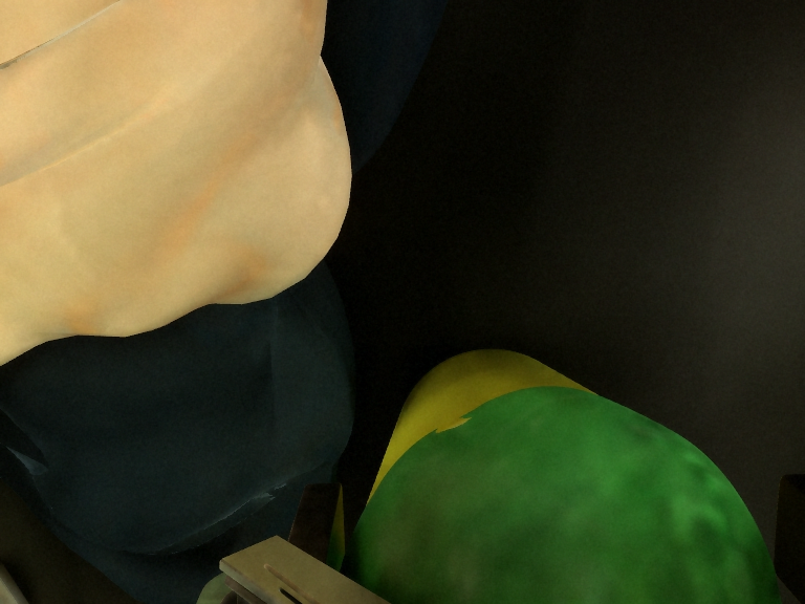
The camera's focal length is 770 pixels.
<question>gap between jaw tips and point (x=47, y=481)?
A. 7.9 centimetres
B. 14.3 centimetres</question>
<answer>B. 14.3 centimetres</answer>
<question>Where's point (x=472, y=298) relative to the claw, left or right?
A. right
B. left</question>
<answer>B. left</answer>
<question>what correction lines the end effector up with point (x=370, y=155)? horizontal and vertical
A. 3.8 centimetres to the right; 7.2 centimetres down
B. 3.8 centimetres to the left; 7.2 centimetres down
C. 3.8 centimetres to the left; 7.2 centimetres up
D. 3.8 centimetres to the right; 7.2 centimetres up</question>
<answer>C. 3.8 centimetres to the left; 7.2 centimetres up</answer>
<question>Measure how far point (x=472, y=298) sits above or below the gripper's centerline in the wrist view.
A. 3.1 centimetres up
B. 3.1 centimetres down</question>
<answer>A. 3.1 centimetres up</answer>
<question>Forward gap along the gripper's axis between gripper tips and point (x=370, y=155)? Report lengths in centimeters.</question>
<answer>1.8 centimetres</answer>
<question>How far is point (x=472, y=298) from me, looking through this camera?
A. 62.0 centimetres
B. 22.3 centimetres
C. 103.4 centimetres
D. 37.2 centimetres</question>
<answer>B. 22.3 centimetres</answer>
